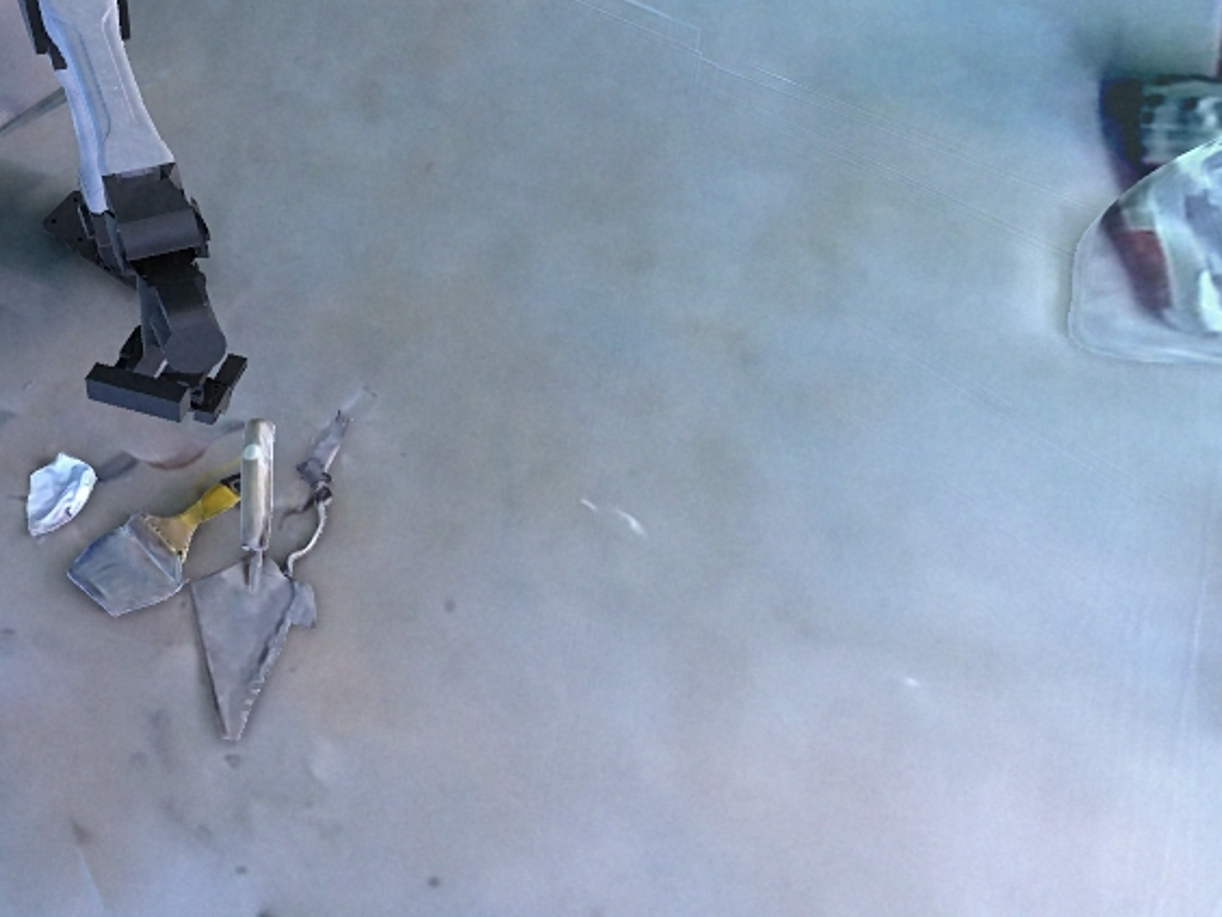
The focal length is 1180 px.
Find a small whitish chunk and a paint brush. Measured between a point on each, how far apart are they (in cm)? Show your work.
Small whitish chunk: at (61, 504), depth ≈ 135.6 cm
Paint brush: at (120, 562), depth ≈ 135.1 cm
Gap across the image ≈ 9.7 cm
Depth gap = 135.6 − 135.1 = 0.5 cm
Total distance = √(gap across the image² + depth gap²) = √(9.7² + 0.5²) = 9.7 cm
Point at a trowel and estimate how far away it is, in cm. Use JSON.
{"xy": [232, 597], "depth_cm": 136.9}
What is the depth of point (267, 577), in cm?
139.0
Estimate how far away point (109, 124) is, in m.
1.03
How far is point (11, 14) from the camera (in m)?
1.36
